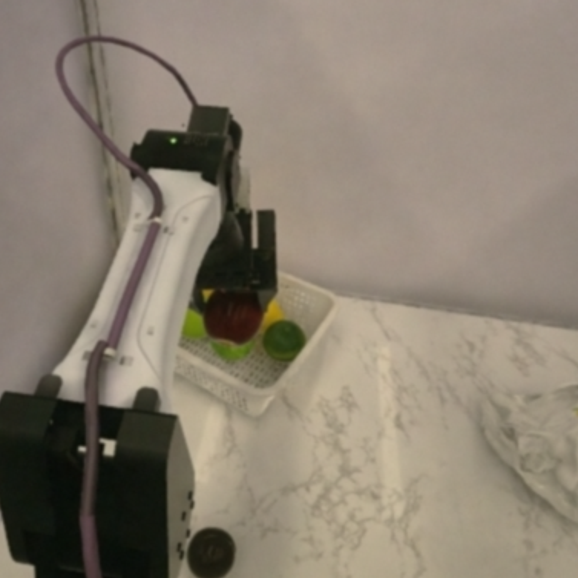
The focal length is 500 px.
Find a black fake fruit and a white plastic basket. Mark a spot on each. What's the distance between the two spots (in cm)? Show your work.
Black fake fruit: pixel (209, 543), depth ≈ 57.2 cm
White plastic basket: pixel (249, 400), depth ≈ 72.9 cm
Difference across the image ≈ 12.2 cm
Depth difference = 72.9 - 57.2 = 15.7 cm
Distance = √(difference across the image² + depth difference²) = √(12.2² + 15.7²) = 19.9 cm
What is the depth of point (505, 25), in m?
0.702
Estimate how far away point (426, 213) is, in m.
0.894
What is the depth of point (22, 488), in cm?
25.1
